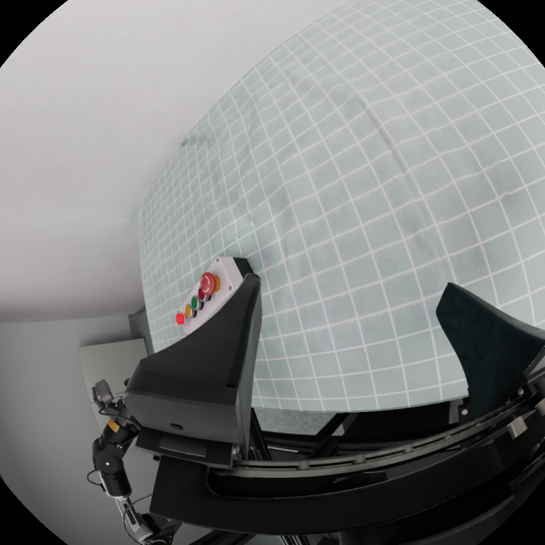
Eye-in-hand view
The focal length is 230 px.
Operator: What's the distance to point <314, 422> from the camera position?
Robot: 116.2 cm
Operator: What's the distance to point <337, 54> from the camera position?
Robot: 27.7 cm
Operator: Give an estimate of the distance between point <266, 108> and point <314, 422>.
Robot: 145.2 cm
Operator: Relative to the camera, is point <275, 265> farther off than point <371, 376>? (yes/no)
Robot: yes
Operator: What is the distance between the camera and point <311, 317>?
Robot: 33.3 cm
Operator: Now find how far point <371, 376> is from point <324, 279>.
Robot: 14.9 cm
